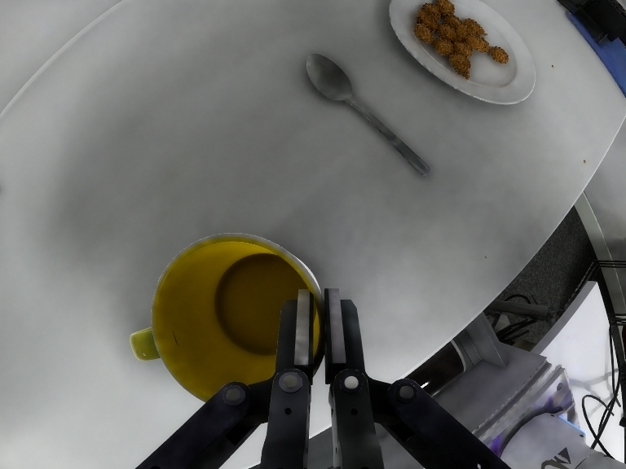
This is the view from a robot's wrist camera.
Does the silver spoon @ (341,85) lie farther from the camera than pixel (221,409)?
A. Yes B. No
A. Yes
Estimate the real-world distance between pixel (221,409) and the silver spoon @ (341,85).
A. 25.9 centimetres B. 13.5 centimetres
A. 25.9 centimetres
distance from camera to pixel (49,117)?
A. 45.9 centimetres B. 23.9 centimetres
B. 23.9 centimetres
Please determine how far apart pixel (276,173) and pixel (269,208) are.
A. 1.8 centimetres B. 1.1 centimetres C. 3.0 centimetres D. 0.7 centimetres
C. 3.0 centimetres
